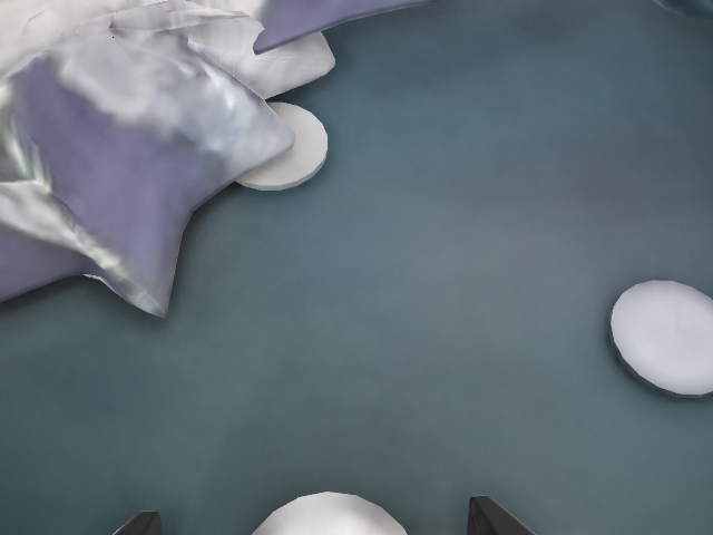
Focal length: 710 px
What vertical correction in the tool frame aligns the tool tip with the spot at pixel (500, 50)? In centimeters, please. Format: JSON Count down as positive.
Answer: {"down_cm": -6.0}
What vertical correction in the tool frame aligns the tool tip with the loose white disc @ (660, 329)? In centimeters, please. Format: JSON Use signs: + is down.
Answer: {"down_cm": -1.3}
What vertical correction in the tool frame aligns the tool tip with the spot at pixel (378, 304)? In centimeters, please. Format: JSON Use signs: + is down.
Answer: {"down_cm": -1.6}
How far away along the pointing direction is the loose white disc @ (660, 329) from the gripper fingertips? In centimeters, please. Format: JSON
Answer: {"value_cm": 3.9}
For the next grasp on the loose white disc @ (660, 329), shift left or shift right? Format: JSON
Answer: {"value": "right"}
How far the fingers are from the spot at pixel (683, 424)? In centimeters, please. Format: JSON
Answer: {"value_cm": 7.5}
